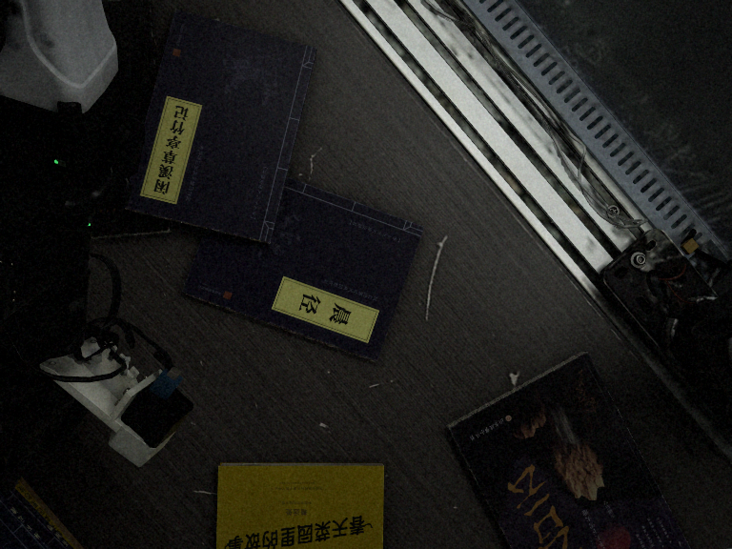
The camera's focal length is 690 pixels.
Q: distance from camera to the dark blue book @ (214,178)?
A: 59.8 cm
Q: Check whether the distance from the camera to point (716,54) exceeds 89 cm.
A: no
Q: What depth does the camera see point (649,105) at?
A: 64.9 cm
